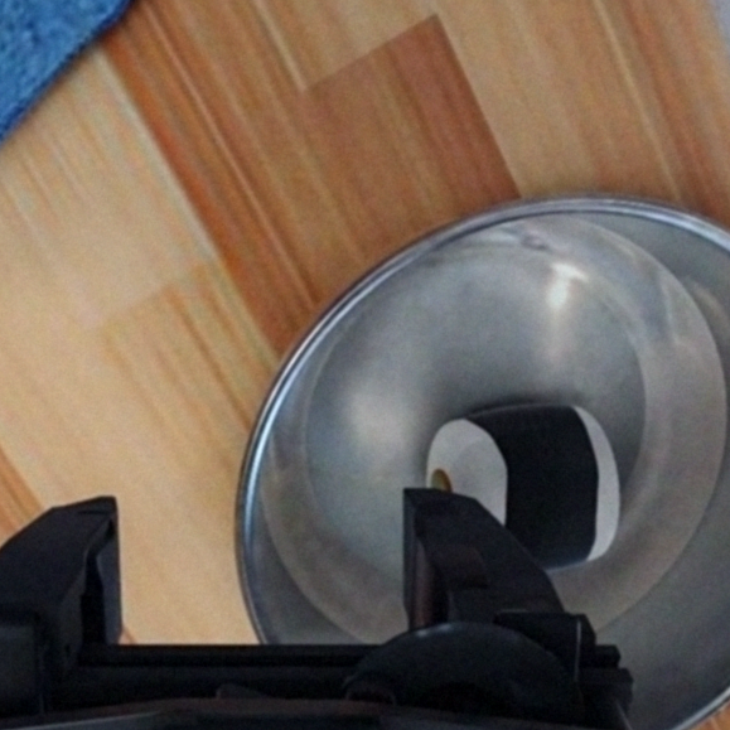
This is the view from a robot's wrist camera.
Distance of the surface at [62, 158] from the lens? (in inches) 9.8in
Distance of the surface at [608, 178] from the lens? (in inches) 10.8in
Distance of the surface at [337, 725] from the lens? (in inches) 5.9in
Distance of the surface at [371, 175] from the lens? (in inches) 10.4in
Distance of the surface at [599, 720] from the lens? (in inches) 6.6in
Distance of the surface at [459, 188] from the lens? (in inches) 10.6in
